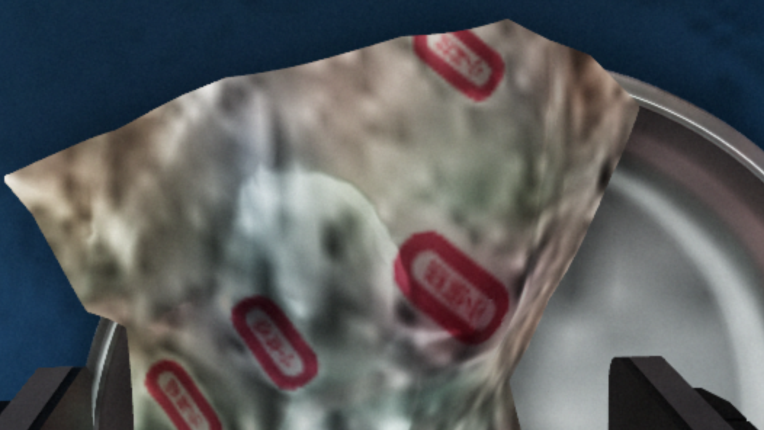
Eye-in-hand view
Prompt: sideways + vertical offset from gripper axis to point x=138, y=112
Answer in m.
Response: 0.037 left, 0.045 up

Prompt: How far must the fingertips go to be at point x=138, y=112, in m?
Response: 0.063

